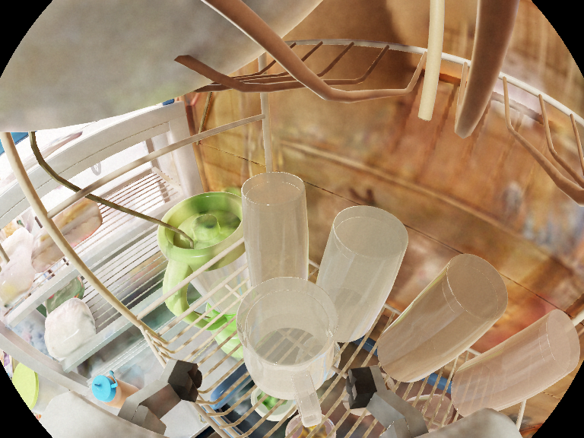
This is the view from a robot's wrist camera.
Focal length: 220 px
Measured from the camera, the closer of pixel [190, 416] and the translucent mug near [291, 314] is the translucent mug near [291, 314].
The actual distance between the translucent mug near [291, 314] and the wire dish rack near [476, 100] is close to 0.13 m.
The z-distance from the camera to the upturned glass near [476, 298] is 0.10 m.
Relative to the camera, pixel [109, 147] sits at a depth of 0.24 m.
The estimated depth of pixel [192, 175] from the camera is 0.38 m.
